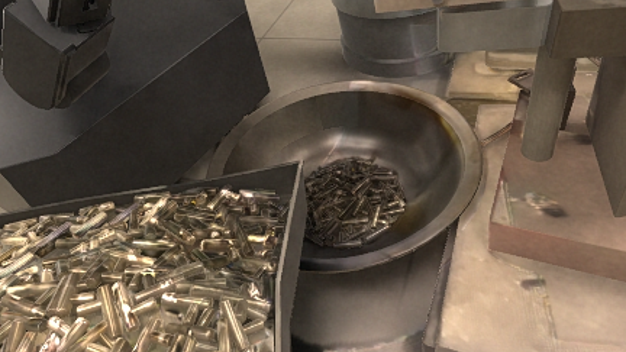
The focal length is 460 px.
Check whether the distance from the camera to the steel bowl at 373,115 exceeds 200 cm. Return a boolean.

false

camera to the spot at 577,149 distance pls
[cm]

64.2

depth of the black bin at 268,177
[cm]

61.1

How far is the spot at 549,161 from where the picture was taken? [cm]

63.6

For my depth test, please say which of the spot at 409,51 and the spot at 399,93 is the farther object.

spot at 409,51

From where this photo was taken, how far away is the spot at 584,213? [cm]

56.8

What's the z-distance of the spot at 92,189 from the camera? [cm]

77.9

